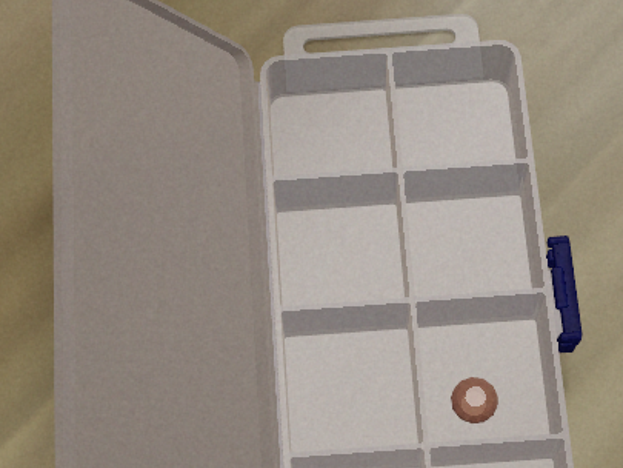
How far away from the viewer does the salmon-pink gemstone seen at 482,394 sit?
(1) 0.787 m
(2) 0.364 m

(2)

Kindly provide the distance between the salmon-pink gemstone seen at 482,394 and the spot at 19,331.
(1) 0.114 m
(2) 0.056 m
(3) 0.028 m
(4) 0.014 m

(1)

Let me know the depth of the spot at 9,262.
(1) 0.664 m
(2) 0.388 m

(2)

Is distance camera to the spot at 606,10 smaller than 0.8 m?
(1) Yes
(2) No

(1)

